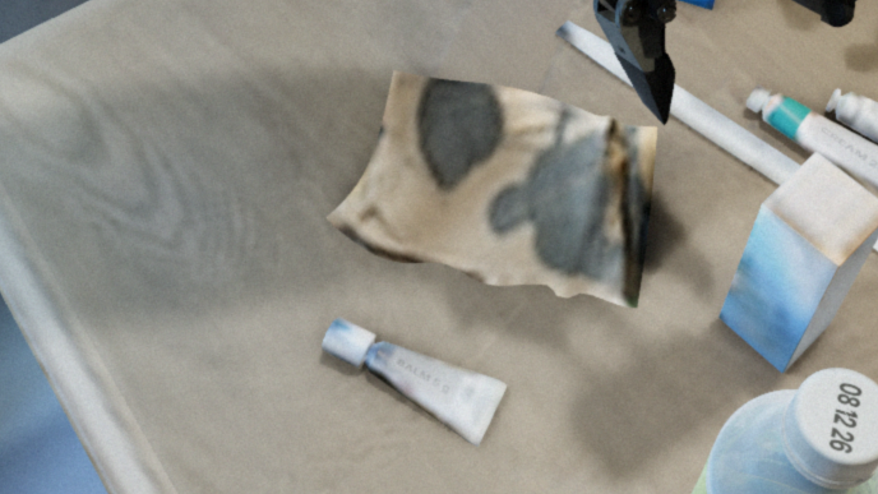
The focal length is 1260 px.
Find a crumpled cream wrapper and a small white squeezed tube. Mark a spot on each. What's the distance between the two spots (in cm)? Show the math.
Crumpled cream wrapper: pixel (558, 171), depth ≈ 65.3 cm
Small white squeezed tube: pixel (425, 379), depth ≈ 60.1 cm
Gap in the image plane ≈ 11.7 cm
Depth gap = 65.3 - 60.1 = 5.2 cm
Total distance = √(gap in the image plane² + depth gap²) = √(11.7² + 5.2²) = 12.8 cm
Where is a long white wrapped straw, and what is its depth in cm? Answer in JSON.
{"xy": [708, 125], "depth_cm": 69.0}
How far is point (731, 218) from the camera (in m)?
0.661
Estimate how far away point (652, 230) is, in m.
0.657
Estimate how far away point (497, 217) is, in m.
0.654
